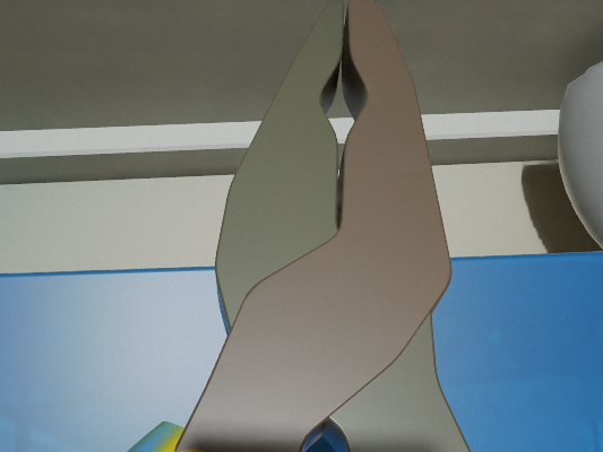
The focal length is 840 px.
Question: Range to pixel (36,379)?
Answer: roughly 25.2 cm

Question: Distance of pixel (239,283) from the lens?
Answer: roughly 10.4 cm

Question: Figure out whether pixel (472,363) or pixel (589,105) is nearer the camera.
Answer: pixel (472,363)

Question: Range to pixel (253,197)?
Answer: roughly 10.9 cm

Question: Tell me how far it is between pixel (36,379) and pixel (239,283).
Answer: roughly 16.9 cm

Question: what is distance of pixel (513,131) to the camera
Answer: roughly 73.3 cm

